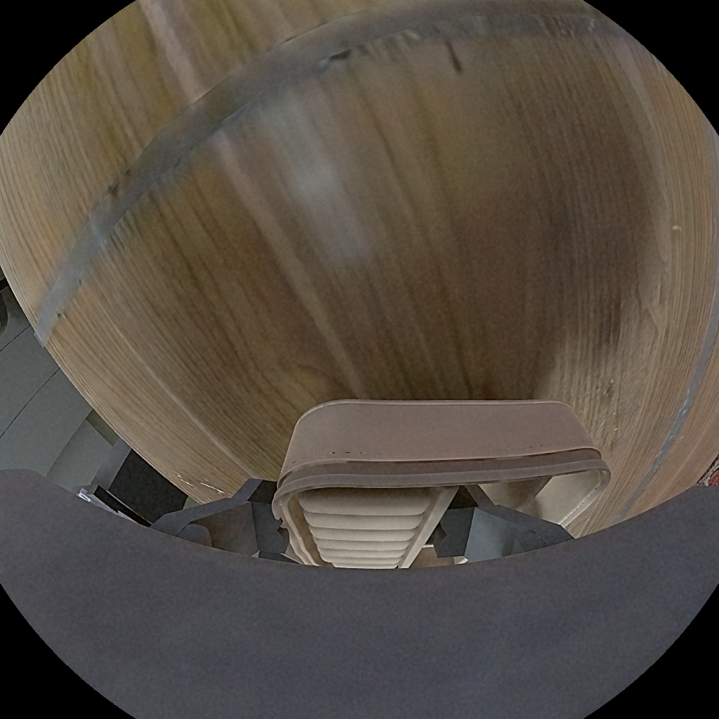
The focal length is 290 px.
Are the camera and point (590, 298) less than 2 inches apart?
Answer:
no
Tell me the distance from the viewpoint to point (585, 229). [inches] Round it.
Answer:
about 3 inches
Tell me the distance from the camera to point (239, 471). [inches] Round it.
Answer:
about 7 inches
how far away is point (126, 437) from the camera in this shot
[inches] Round it.
Answer:
about 7 inches
What is the distance between the camera and point (111, 172)? [inches] Round it.
Answer:
about 3 inches
